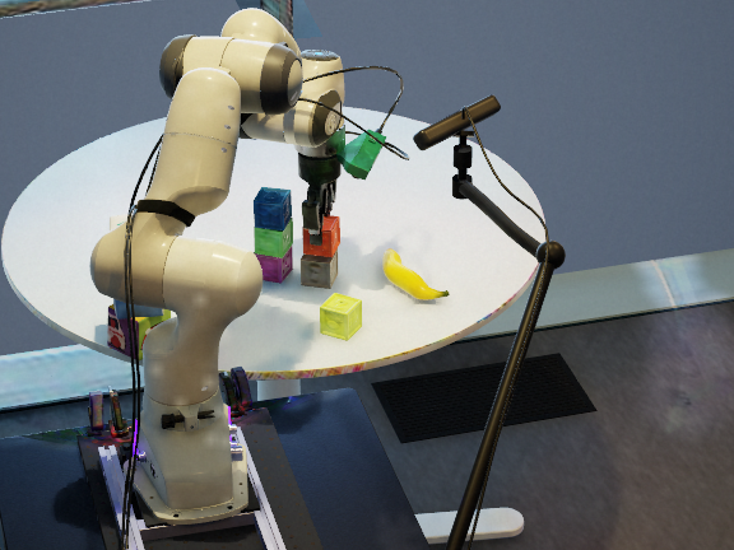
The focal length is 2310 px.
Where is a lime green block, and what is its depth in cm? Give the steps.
Pixel: (335, 318)
Edges: (340, 294), (340, 338)
Size in the image = 338 - 294 = 44 px
Real size ≈ 7.7 cm
Distance from the camera = focal length × real size / size in the image = 2310 × 7.7 / 44 = 404.2 cm
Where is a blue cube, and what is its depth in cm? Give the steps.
Pixel: (268, 211)
Edges: (272, 188), (272, 228)
Size in the image = 228 - 188 = 40 px
Real size ≈ 7.2 cm
Distance from the camera = focal length × real size / size in the image = 2310 × 7.2 / 40 = 415.8 cm
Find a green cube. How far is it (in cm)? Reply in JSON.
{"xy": [269, 242], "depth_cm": 405.6}
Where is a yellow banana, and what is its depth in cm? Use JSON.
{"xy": [404, 275], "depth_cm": 404.0}
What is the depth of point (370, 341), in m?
3.915
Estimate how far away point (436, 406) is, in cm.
504.3
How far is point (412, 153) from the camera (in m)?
4.522
